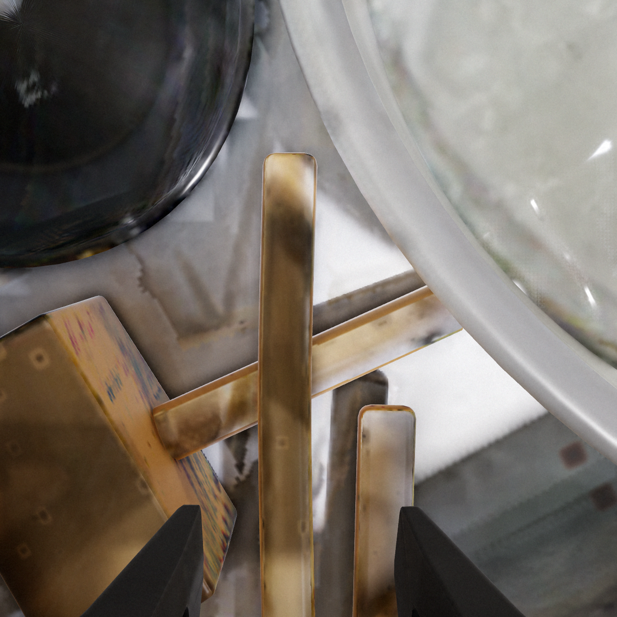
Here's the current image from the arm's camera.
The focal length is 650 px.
the surface at (518, 369) z distance from camera - 9.8 centimetres
lens-to-surface at (319, 596) distance - 19.6 centimetres
distance camera to the surface at (466, 541) - 19.4 centimetres
Euclidean distance the surface at (27, 141) to the surface at (156, 339) - 6.2 centimetres
est. distance the surface at (466, 541) to the surface at (518, 369) - 11.3 centimetres
the surface at (156, 339) camera distance - 18.4 centimetres
camera-to-surface at (27, 141) distance - 17.2 centimetres
the surface at (319, 596) to the surface at (440, 444) straight line - 5.9 centimetres
